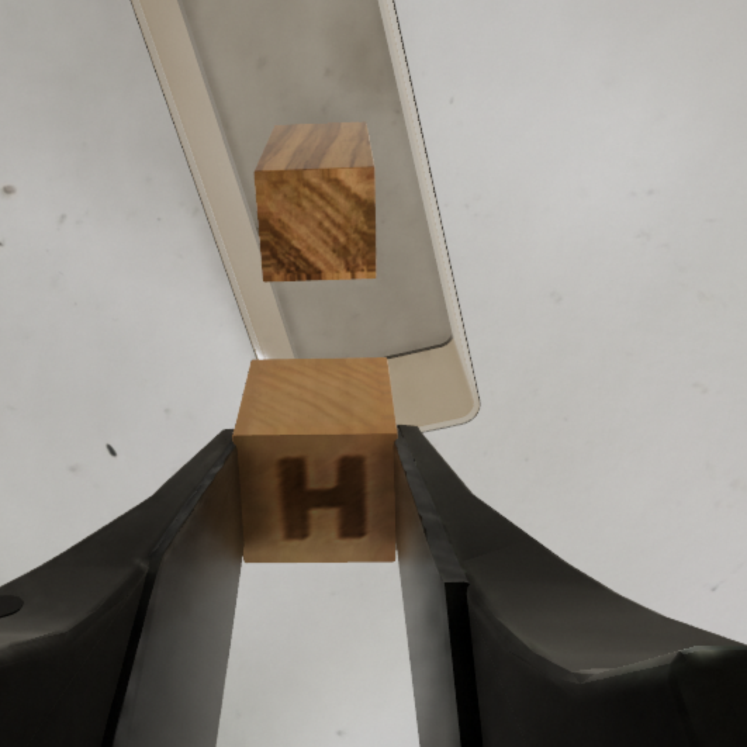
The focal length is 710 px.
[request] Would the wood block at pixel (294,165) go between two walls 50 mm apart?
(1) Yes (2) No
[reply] (1) Yes
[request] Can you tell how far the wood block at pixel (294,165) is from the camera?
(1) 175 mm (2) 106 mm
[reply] (1) 175 mm
